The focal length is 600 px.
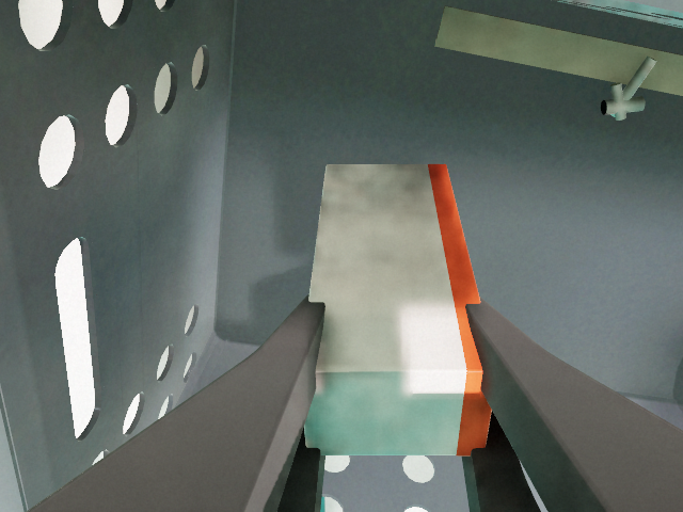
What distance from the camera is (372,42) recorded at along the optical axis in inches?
6.73

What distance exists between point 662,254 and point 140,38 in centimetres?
18.2

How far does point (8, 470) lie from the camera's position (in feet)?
0.376

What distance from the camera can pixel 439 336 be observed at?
96 millimetres

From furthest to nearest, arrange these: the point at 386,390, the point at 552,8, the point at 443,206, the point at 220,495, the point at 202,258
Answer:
the point at 202,258 > the point at 552,8 > the point at 443,206 > the point at 386,390 > the point at 220,495

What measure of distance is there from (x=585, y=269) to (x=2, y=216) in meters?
0.184

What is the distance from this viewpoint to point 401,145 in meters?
0.189

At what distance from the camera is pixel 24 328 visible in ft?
0.345

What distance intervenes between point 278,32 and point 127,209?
7.1 cm

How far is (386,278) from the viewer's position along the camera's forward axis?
0.110 m

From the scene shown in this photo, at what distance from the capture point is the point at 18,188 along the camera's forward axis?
0.308 feet

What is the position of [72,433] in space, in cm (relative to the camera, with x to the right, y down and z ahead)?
(-5.9, 3.9, 13.4)

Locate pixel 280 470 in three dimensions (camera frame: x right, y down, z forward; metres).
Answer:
(-0.007, 0.023, 0.065)

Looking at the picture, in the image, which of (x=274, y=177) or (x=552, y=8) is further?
(x=274, y=177)

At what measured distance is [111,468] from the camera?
0.055 m

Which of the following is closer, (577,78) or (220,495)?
(220,495)

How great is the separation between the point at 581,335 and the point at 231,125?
6.01 inches
